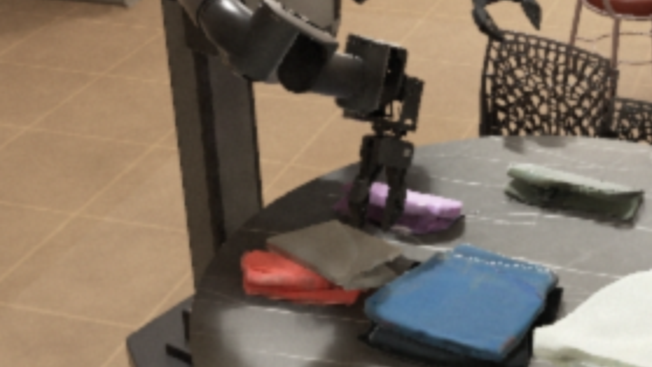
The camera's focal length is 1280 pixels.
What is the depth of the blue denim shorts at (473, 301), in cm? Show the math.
Physical size ~ 25.2 cm
Edges: (395, 279), (534, 319)
Size in pixels = sqrt((534 - 395)**2 + (319 - 279)**2) = 145 px
Depth = focal length * physical size / size in pixels = 1280 * 25.2 / 145 = 222.5 cm
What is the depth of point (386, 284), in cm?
219.3
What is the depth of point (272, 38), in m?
1.98
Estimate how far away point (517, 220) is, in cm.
248.4
